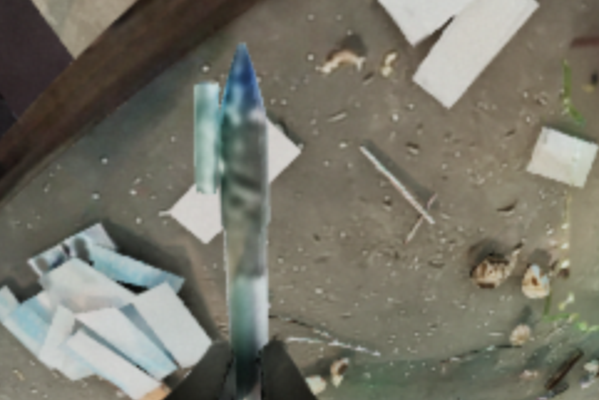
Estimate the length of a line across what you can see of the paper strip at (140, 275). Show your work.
Actual size: about 4.0 cm
Edges: (92, 257), (178, 290)
Size in the image = sqrt((178 - 92)^2 + (290 - 257)^2) = 92 px
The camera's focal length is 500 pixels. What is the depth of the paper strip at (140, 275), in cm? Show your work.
Distance from the camera = focal length * actual size / size in the image = 500 * 4.0 / 92 = 21.7 cm
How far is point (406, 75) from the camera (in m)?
0.180
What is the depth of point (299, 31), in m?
0.175
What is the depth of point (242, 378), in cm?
10.6
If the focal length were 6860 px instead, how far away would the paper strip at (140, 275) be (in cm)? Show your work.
Distance from the camera = focal length * actual size / size in the image = 6860 * 4.0 / 92 = 298.3 cm
